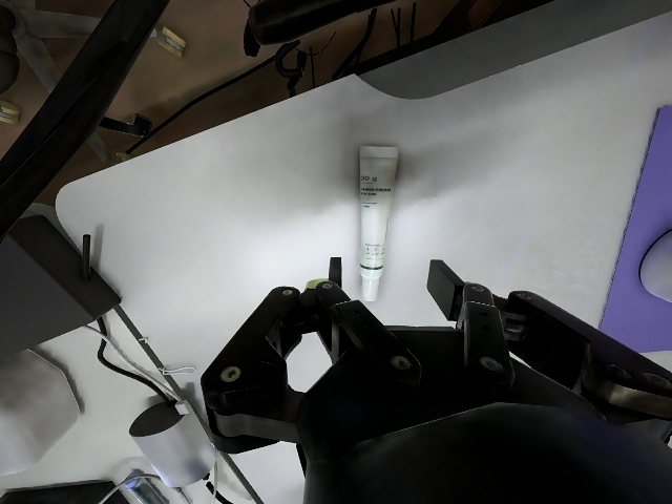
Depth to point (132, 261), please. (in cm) 26.8 cm
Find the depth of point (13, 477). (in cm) 39.9 cm
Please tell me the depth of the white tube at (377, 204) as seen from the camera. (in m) 0.228 m
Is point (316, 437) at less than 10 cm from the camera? Yep
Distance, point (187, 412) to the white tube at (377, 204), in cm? 32.6 cm
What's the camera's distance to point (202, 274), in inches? 10.7 in
